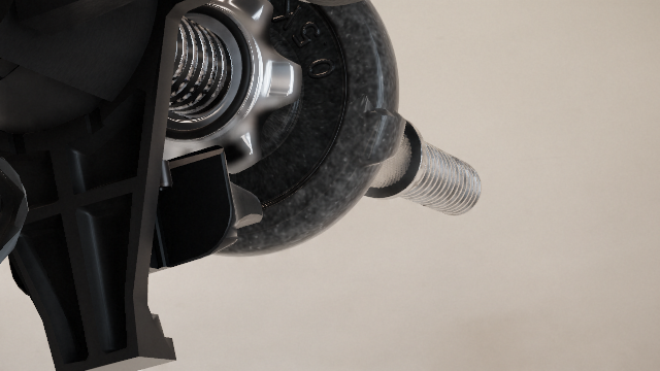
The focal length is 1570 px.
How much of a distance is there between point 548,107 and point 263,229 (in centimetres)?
45.4

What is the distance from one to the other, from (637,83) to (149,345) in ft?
2.00

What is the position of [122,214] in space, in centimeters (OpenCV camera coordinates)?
(-4.5, 0.6, 33.8)

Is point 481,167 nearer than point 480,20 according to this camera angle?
Yes

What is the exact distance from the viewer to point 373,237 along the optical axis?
0.77 metres

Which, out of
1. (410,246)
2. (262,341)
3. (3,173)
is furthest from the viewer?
(410,246)

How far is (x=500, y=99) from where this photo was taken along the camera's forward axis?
88.1 cm

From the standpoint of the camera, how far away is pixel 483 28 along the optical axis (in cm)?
95.4

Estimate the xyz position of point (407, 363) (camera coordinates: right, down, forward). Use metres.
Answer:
(0.034, 0.078, 0.686)

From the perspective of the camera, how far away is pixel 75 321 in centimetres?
33.8

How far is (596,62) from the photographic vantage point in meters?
0.92

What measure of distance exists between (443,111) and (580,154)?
82 mm

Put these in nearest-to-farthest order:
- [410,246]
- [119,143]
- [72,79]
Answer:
[72,79] → [119,143] → [410,246]

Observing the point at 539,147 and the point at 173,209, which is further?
the point at 539,147

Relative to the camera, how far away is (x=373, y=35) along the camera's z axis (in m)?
0.44

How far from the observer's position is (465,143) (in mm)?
841

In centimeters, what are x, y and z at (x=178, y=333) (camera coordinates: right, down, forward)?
(-6.7, 6.6, 70.3)

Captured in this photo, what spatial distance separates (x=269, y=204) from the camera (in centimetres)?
44.6

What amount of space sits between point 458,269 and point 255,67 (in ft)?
1.12

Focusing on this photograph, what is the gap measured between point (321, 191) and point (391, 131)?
0.03 meters

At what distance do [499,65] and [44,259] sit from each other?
0.60 m

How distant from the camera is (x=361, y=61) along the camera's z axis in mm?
441

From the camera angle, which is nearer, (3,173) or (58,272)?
(3,173)
